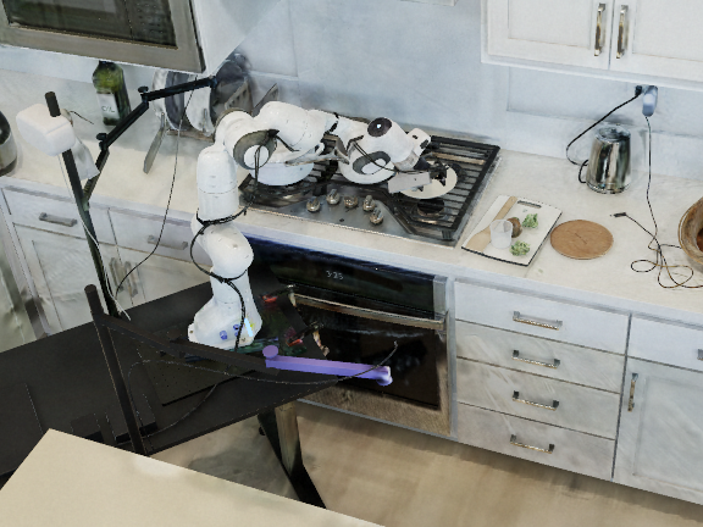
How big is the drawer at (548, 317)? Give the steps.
Real span: about 52.4 cm
Endpoints: (455, 298), (627, 333)
Apparent span = sqrt((627 - 455)^2 + (333 - 298)^2) = 176 px
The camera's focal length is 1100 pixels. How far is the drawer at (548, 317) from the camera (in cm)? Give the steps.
Distance = focal length * real span / apparent span = 1100 * 52.4 / 176 = 327.5 cm
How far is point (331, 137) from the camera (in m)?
3.878
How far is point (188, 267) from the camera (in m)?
3.797
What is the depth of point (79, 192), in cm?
314.3
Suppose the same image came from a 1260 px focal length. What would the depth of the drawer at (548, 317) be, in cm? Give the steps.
Distance = focal length * real span / apparent span = 1260 * 52.4 / 176 = 375.1 cm
